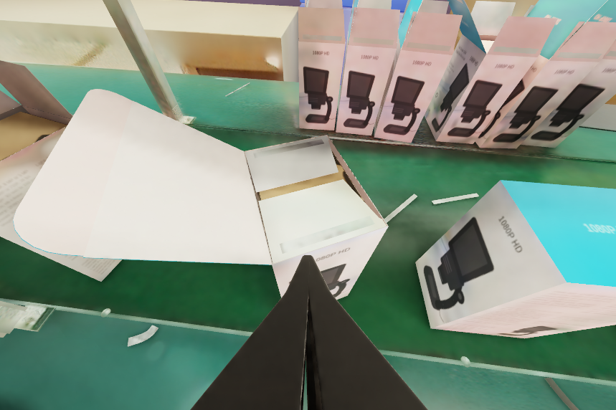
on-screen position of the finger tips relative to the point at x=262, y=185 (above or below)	below
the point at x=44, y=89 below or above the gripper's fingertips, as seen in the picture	above
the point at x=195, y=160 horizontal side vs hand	left
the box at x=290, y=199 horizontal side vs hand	left
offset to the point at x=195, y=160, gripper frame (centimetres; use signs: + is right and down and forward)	[-9.8, -2.1, 10.1]
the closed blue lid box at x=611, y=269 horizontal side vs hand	right
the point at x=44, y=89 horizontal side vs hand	left
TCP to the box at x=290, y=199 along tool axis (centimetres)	10.8
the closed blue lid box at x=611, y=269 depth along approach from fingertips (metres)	0.048
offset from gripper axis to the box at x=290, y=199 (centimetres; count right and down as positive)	[-1.8, 2.3]
